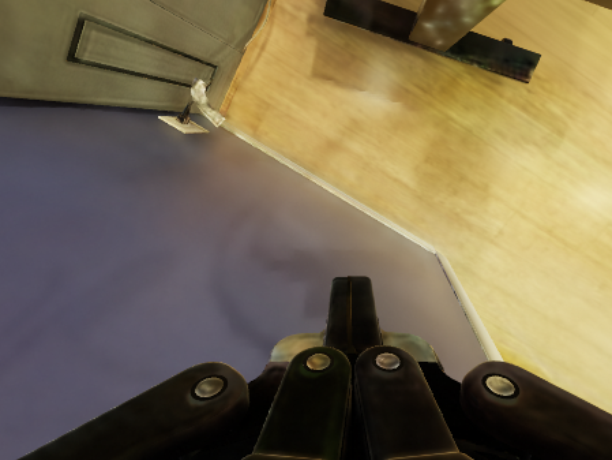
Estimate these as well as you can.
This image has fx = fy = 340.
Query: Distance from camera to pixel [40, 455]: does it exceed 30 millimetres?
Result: yes
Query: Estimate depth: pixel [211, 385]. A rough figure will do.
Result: That's 6 centimetres.
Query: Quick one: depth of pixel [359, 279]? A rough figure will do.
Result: It's about 10 centimetres away.
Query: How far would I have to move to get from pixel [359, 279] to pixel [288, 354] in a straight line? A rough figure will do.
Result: Roughly 3 centimetres in a straight line.
